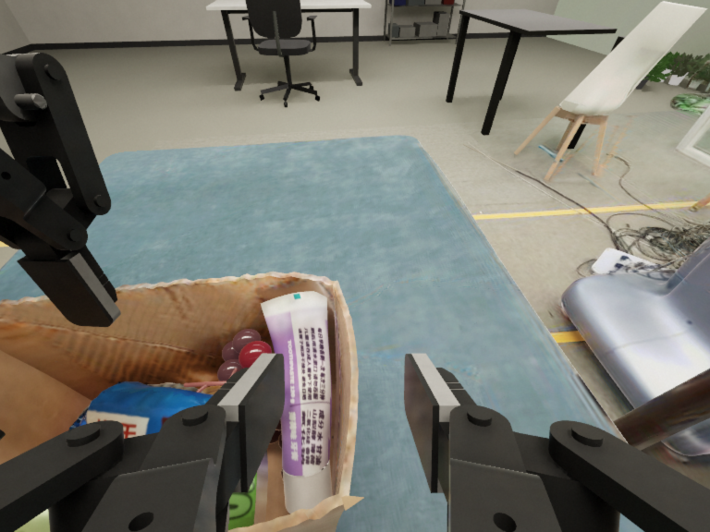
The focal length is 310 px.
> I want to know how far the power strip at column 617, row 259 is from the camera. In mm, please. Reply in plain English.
1457 millimetres from the camera.
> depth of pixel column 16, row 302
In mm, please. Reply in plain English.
Close to 194 millimetres.
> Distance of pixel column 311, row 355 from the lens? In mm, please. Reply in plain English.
218 millimetres.
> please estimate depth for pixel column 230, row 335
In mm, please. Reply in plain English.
Roughly 244 millimetres from the viewpoint.
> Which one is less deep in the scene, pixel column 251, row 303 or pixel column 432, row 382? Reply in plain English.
Pixel column 432, row 382 is the nearer one.
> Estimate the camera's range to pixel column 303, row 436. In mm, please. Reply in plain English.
The camera is 208 millimetres from pixel column 303, row 436.
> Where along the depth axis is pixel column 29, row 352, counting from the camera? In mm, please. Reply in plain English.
I'd say 217 millimetres.
